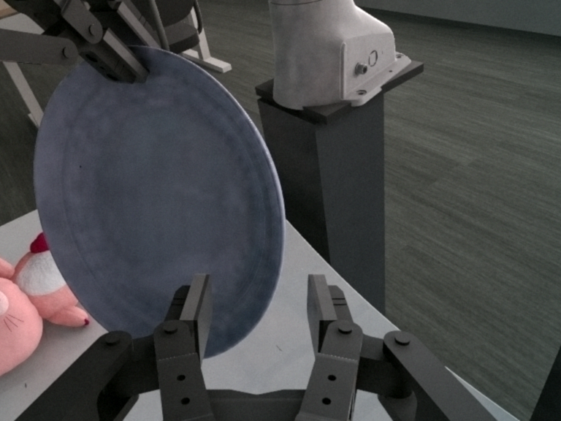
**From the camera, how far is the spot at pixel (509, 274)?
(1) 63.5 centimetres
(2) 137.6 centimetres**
2

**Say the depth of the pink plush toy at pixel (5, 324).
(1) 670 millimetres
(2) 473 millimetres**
2

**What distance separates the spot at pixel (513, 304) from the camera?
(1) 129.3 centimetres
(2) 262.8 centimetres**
1

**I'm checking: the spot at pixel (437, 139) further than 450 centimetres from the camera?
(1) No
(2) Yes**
1

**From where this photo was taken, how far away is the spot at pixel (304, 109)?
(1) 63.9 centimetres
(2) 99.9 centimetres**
1

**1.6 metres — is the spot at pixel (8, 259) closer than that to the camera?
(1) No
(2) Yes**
2

